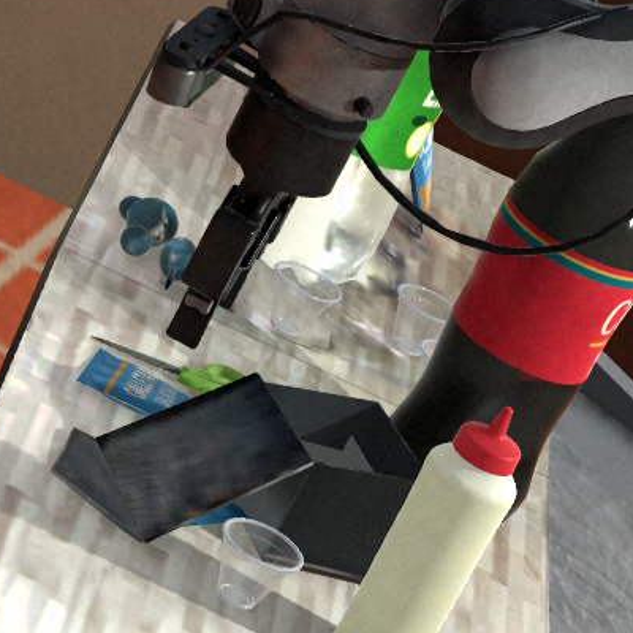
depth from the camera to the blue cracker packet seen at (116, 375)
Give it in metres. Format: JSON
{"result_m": 2.14}
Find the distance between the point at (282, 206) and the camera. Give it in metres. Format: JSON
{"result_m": 2.09}
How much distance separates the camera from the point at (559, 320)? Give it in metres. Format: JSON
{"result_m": 2.10}
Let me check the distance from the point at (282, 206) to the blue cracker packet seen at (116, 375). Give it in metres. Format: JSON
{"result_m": 0.16}
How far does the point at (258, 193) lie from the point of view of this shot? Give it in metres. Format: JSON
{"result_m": 2.04}
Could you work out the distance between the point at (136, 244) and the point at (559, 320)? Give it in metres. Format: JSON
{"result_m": 0.38}
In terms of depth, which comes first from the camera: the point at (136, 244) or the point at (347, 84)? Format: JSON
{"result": "point at (347, 84)"}
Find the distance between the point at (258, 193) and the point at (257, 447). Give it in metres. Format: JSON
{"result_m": 0.16}
